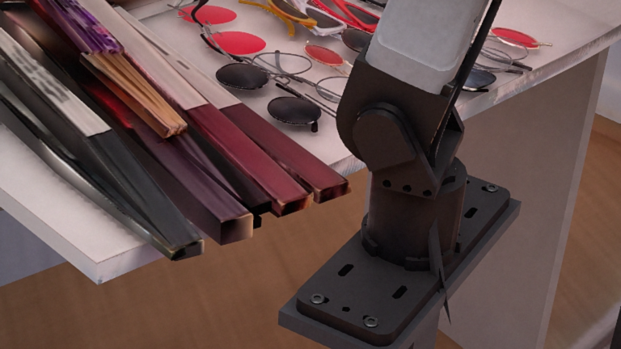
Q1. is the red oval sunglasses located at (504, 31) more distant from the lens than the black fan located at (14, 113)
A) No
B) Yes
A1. B

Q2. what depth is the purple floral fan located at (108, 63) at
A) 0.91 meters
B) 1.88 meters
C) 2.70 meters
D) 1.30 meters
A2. A

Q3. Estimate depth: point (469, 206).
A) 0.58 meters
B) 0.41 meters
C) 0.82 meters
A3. C

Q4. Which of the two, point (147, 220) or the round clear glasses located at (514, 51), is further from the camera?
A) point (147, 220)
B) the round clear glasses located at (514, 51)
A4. B

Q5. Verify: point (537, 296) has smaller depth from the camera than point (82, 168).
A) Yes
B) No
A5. B

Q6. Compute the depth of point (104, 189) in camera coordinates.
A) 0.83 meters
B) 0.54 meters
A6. A

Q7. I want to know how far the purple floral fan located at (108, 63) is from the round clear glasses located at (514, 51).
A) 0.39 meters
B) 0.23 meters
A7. A

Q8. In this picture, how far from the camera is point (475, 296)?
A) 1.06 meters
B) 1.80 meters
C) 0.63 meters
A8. B

